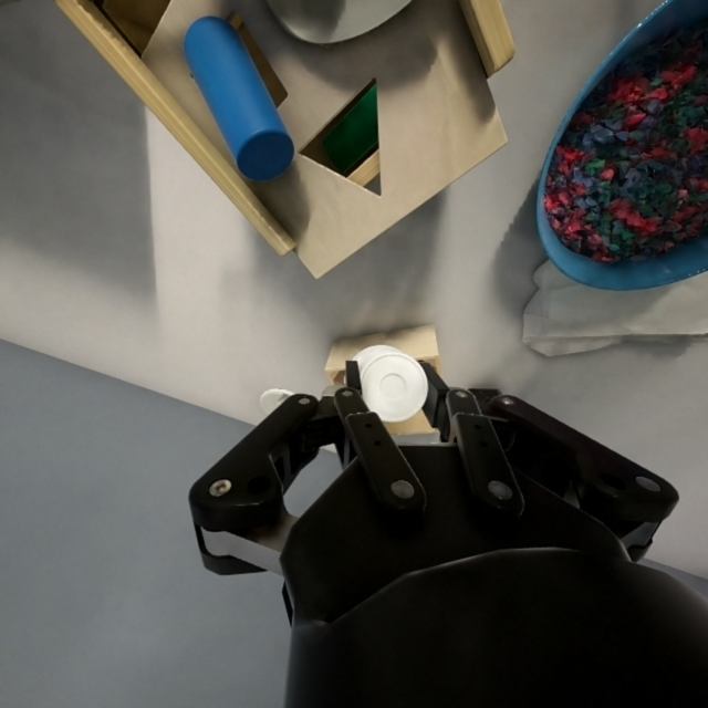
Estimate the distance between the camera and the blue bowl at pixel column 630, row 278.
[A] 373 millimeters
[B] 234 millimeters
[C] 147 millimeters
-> B
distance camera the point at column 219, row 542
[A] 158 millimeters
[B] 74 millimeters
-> B
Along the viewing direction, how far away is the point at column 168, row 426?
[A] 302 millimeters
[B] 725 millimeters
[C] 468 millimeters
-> C
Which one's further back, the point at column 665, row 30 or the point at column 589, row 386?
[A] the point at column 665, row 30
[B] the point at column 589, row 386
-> B
